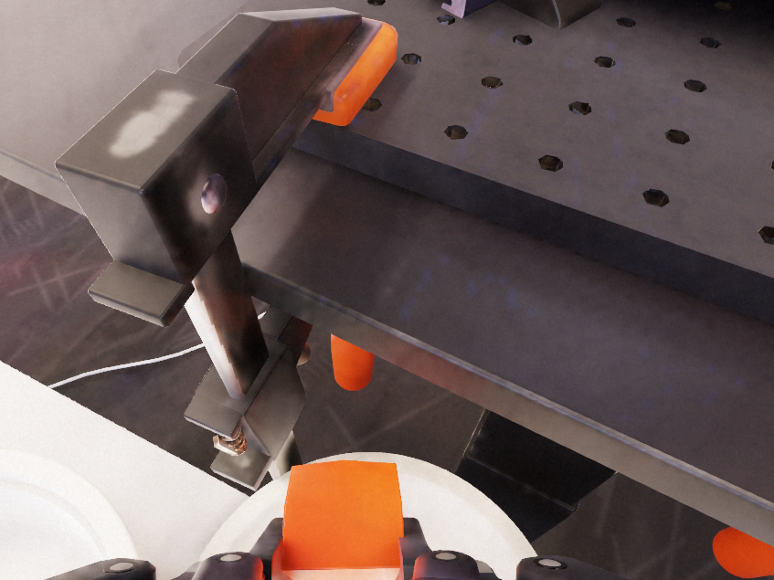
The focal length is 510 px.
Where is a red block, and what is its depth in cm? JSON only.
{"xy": [336, 498], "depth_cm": 12.5}
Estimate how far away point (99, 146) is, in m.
0.079
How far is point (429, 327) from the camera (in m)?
0.115
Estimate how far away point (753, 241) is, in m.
0.112
